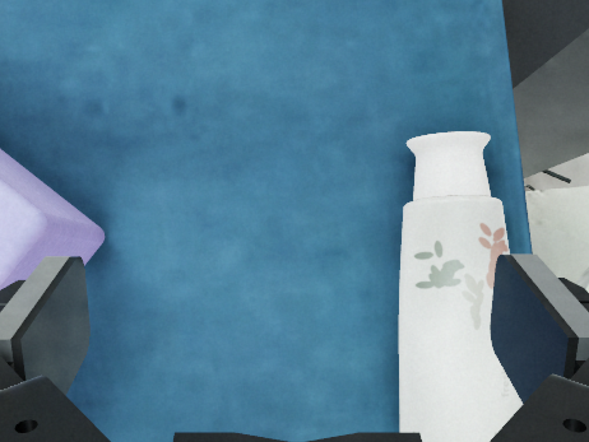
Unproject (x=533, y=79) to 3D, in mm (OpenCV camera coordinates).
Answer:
(133, -79, 398)

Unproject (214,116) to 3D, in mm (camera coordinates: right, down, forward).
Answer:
(-32, -41, 280)

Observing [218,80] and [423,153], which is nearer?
[423,153]

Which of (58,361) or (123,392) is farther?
(123,392)

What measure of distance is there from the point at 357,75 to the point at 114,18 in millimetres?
101

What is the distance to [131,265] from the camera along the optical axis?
27.4cm

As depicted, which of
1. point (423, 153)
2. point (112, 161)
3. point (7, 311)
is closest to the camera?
point (7, 311)

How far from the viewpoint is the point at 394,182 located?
27.9 centimetres

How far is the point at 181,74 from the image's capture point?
0.281 meters

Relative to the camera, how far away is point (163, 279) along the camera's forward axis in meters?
0.274

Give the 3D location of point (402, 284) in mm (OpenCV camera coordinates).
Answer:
(39, 23, 259)

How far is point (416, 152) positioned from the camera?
26.1 cm

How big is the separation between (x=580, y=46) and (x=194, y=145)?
0.194 meters

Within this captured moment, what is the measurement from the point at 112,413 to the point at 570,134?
1.396 feet

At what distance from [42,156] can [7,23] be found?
0.057 metres

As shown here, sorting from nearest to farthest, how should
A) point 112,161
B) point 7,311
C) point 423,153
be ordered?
point 7,311
point 423,153
point 112,161

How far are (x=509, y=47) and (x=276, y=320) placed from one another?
0.245 metres

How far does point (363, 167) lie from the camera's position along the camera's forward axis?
279mm

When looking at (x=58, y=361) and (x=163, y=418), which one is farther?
(x=163, y=418)

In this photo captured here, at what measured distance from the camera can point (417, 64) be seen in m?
0.283

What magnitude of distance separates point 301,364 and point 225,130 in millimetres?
95

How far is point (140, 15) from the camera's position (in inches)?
11.11

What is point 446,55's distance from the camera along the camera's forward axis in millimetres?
284
